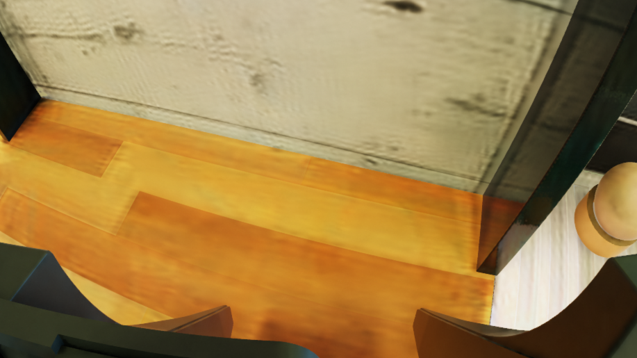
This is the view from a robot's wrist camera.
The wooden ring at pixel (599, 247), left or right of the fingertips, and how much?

right by 150 millimeters

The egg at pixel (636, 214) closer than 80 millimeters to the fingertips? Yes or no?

no

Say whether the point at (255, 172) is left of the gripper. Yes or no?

yes

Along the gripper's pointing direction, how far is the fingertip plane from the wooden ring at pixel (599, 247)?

33 millimeters

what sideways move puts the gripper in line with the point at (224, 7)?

left by 42 millimeters

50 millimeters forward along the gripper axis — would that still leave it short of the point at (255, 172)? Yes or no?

yes

